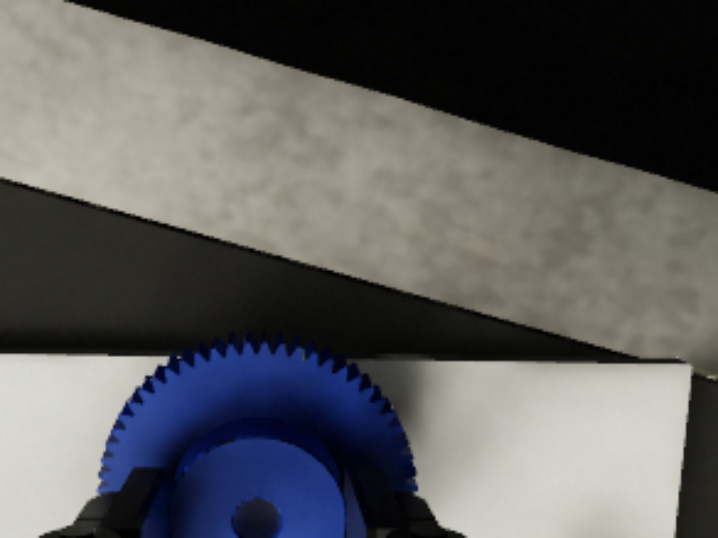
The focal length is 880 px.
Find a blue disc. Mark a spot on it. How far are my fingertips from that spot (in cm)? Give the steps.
Where the fingertips would meet: pixel (257, 529), depth ≈ 16.3 cm
Blue disc: pixel (215, 423), depth ≈ 16.9 cm
Forward = object depth - fingertip depth = 16.9 - 16.3 = 0.6 cm
Right of the fingertips ≈ -0.8 cm
Down from the fingertips ≈ -1.9 cm
Distance = √(forward² + right² + down²) = √(0.6² + (-0.8)² + (-1.9)²) = 2.1 cm
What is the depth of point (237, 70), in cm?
110.5
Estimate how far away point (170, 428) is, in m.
0.169
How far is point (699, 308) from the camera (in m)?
1.161
